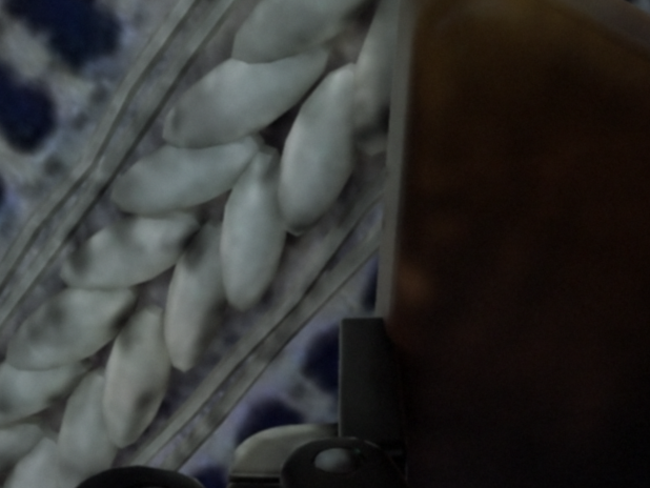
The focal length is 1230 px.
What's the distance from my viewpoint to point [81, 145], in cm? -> Close to 19.5 centimetres.
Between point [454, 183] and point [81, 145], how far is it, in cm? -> Around 7.8 centimetres, point to point.
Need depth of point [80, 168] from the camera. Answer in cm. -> Approximately 19.6 centimetres.
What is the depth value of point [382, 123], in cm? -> Estimated at 16.8 centimetres.
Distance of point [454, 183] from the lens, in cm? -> Approximately 13.9 centimetres.
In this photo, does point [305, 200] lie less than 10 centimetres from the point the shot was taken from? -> no
